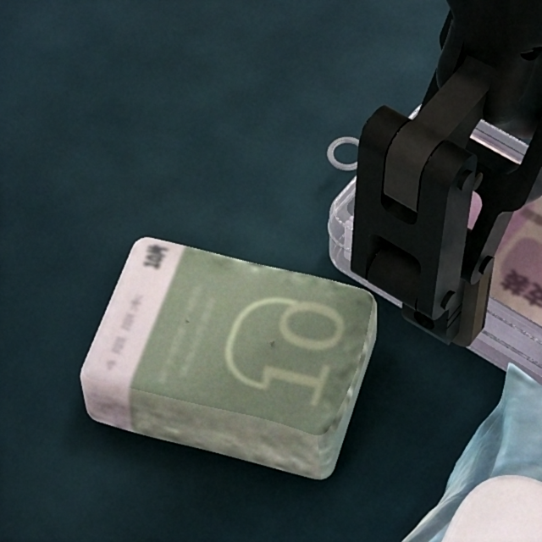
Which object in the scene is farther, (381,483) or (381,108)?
(381,483)

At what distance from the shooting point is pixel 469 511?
1.576 feet

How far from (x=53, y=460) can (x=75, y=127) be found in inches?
4.61

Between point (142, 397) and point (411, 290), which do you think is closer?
point (411, 290)

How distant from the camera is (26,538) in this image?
53.9cm

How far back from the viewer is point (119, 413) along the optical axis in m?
0.55

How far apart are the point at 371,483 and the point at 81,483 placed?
0.263ft

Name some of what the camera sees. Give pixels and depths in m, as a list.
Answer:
- green small box (267,402): 0.532 m

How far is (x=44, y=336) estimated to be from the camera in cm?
57.5

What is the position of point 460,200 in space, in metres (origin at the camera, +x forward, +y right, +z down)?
(0.447, 0.043, -0.016)

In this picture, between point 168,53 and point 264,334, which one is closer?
point 264,334

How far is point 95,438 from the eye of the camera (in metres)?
0.56

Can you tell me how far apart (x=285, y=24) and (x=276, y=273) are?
11.5cm

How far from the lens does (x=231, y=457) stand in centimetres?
55.1

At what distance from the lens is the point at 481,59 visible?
17.65 inches

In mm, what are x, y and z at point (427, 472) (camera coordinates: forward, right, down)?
(548, 43, 56)

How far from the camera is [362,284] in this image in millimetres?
582

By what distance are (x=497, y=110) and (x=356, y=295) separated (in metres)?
0.11
